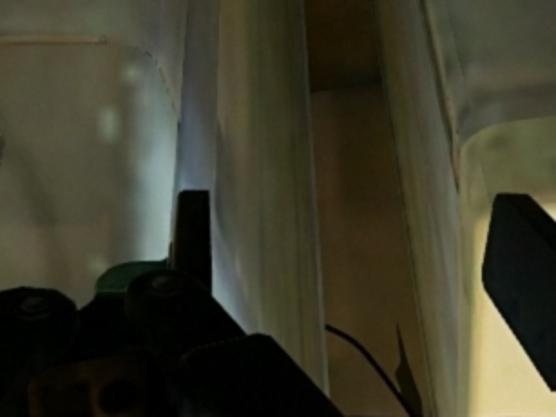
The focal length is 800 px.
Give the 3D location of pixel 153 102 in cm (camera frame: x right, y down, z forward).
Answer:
(-3.8, -3.2, 23.9)

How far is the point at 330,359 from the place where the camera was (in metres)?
1.167

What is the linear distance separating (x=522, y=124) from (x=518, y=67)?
21 mm

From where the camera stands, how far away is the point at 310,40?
4.473 feet

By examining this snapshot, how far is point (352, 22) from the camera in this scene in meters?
1.334

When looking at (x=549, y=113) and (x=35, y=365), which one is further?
(x=549, y=113)

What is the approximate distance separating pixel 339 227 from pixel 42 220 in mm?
1094

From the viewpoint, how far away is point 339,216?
1.303 meters

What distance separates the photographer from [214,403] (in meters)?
0.089

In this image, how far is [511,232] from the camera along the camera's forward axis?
0.157 metres

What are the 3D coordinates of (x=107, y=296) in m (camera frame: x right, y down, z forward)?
(-0.027, 0.014, 0.123)

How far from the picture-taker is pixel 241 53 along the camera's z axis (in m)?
0.465

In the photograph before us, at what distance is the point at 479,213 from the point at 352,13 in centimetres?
114.9

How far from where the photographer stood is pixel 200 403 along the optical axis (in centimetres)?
9.3

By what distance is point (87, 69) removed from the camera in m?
0.235

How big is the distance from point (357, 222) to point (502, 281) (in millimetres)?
1133

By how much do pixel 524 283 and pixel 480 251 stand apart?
0.077 metres

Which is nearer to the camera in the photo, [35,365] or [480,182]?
[35,365]

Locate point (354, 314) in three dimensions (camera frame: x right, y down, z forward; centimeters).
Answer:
(11.0, 15.5, 120.1)

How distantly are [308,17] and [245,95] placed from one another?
0.898 meters
